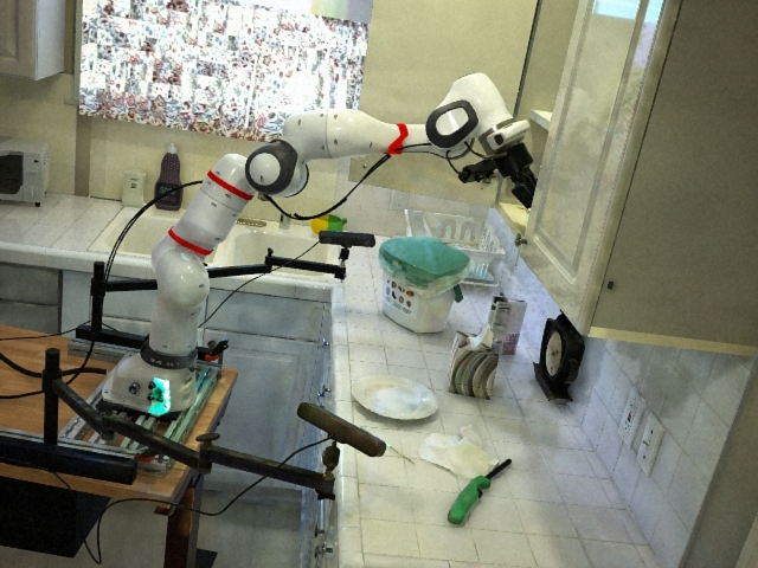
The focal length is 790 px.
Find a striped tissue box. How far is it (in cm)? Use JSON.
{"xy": [468, 366], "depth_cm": 200.4}
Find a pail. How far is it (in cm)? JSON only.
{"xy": [430, 285], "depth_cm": 225.7}
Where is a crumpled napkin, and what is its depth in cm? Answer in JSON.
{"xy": [437, 447], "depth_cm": 173.7}
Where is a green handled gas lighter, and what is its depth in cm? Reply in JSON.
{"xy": [461, 503], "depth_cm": 155.3}
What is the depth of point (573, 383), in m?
2.061
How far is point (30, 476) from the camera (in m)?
1.663
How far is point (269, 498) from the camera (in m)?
3.001
